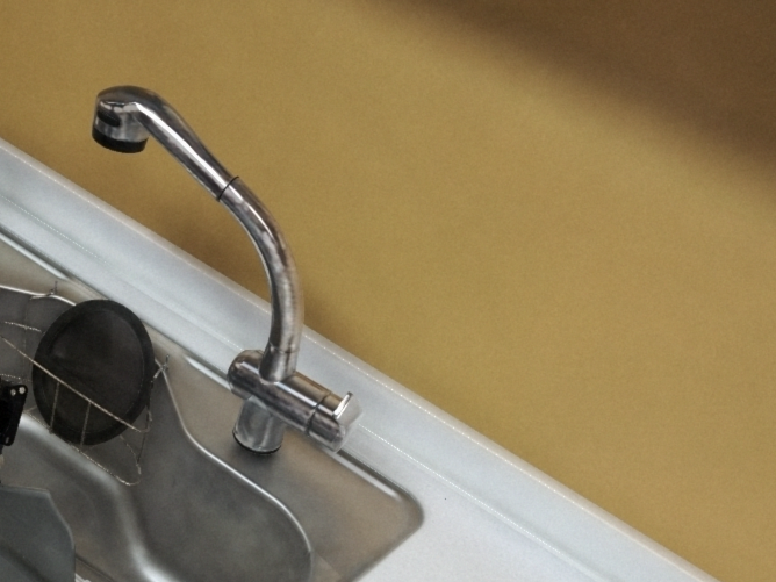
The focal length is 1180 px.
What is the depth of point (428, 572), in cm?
108.5
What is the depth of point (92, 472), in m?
1.377
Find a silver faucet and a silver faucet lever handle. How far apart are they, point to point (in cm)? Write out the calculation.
Silver faucet: pixel (266, 390), depth ≈ 113.8 cm
Silver faucet lever handle: pixel (328, 418), depth ≈ 111.4 cm
Gap across the image ≈ 6.4 cm
Depth gap = 113.8 - 111.4 = 2.4 cm
Total distance = √(gap across the image² + depth gap²) = √(6.4² + 2.4²) = 6.8 cm
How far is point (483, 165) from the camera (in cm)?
107.4
